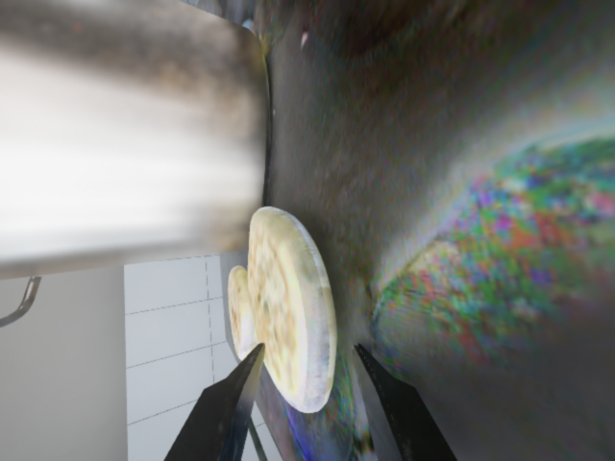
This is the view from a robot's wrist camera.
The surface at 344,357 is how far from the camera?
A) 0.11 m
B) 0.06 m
A

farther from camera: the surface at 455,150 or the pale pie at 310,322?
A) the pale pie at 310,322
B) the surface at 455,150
A

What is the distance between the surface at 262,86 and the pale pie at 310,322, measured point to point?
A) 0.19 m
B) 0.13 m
A

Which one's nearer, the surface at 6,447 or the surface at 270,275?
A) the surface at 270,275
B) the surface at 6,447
A

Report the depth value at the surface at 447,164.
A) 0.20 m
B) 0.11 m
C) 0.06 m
C

